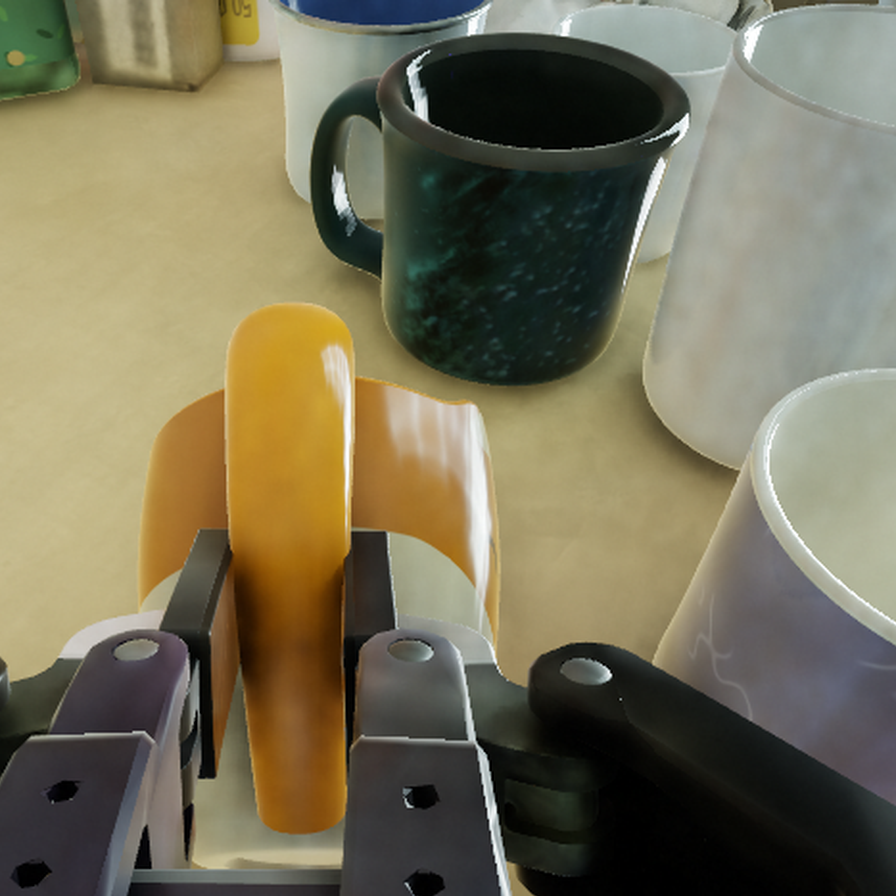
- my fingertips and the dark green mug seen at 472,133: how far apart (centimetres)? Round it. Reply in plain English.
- Around 25 cm, I'd say.
